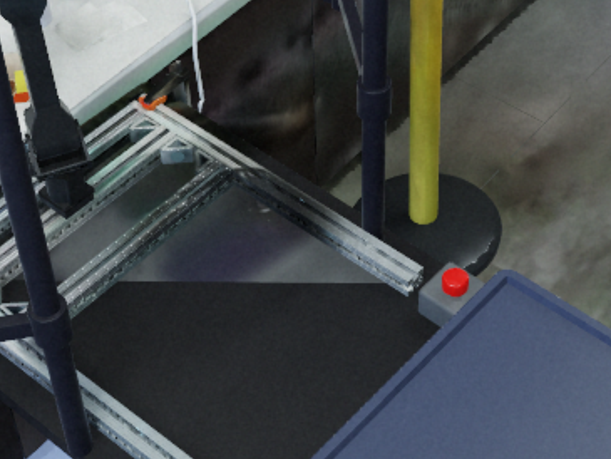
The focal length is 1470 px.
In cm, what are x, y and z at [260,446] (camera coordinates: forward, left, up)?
(205.7, 6.3, -30.0)

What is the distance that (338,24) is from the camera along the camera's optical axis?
306.5 centimetres

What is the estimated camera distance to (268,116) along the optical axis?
301.5cm

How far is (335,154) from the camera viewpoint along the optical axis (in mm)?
3341

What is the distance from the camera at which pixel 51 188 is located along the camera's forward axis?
7.439 feet

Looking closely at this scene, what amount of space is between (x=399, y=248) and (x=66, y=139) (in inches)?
21.18

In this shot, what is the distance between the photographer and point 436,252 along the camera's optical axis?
329.3 cm

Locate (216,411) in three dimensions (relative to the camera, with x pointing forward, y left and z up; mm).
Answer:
(2098, 125, -257)

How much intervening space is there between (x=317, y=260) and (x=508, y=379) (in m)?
0.45

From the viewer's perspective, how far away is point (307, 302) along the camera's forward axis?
7.294ft

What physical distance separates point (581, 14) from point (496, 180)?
666mm

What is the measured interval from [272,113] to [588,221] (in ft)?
2.80

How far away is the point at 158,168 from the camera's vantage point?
95.07 inches

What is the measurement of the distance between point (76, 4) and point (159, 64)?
19.6cm

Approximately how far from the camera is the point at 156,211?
2.30 m

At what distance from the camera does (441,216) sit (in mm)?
3351

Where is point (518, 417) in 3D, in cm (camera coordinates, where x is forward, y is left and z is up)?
(188.7, -27.2, -24.1)

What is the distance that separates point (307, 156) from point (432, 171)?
278 millimetres
